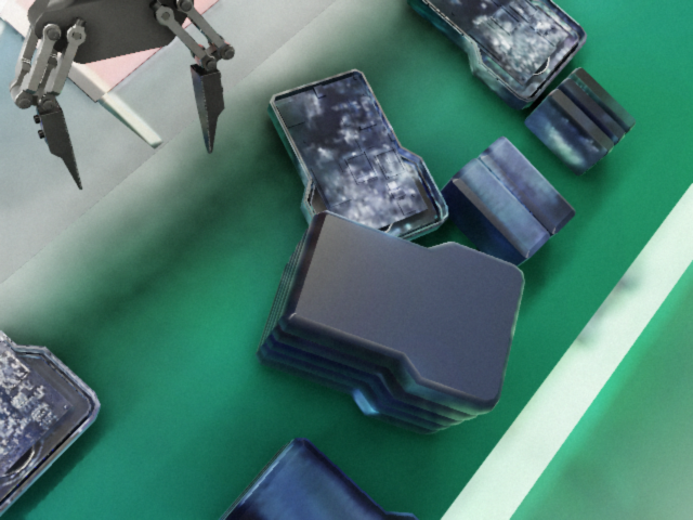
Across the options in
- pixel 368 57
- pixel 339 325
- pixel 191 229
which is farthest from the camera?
pixel 368 57

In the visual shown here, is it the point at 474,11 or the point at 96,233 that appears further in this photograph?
the point at 474,11

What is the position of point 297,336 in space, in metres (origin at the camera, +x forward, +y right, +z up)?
(0.521, -0.031, -0.047)

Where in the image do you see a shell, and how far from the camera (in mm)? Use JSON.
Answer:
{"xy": [471, 321], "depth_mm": 523}

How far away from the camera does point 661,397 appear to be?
67.6 centimetres

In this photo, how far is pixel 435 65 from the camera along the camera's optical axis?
0.73m

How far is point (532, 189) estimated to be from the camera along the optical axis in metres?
0.65

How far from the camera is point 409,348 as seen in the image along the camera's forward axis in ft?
1.67

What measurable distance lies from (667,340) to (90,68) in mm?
510

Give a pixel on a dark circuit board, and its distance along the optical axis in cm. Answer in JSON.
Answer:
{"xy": [368, 156], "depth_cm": 65.7}

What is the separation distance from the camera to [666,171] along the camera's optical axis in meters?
0.75

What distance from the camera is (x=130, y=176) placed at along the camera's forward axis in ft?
2.05

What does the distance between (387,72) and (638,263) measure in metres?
0.27

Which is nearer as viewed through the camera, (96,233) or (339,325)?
(339,325)

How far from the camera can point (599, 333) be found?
0.68 metres

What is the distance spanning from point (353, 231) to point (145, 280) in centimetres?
17.2

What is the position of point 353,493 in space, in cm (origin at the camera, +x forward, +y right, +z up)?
(53.3, 0.4, -14.8)

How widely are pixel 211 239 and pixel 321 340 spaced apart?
0.516 feet

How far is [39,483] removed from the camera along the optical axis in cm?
54.4
